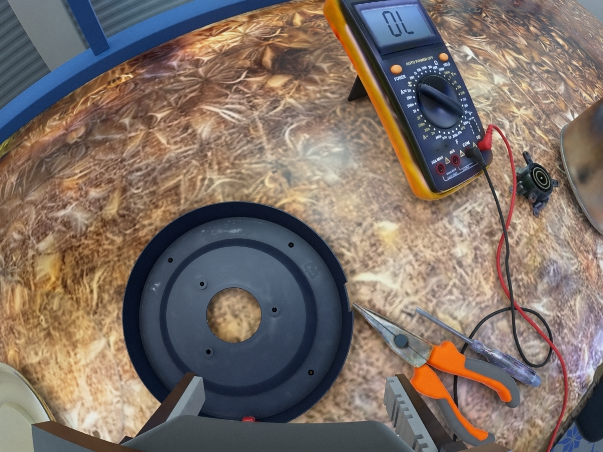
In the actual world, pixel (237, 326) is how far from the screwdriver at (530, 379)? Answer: approximately 233 mm
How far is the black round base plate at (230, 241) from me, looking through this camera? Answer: approximately 217 mm
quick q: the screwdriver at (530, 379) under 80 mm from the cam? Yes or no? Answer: no
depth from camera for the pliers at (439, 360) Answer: approximately 180 mm
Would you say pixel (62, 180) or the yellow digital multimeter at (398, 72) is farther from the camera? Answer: pixel (62, 180)
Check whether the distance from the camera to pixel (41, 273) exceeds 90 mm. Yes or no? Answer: yes
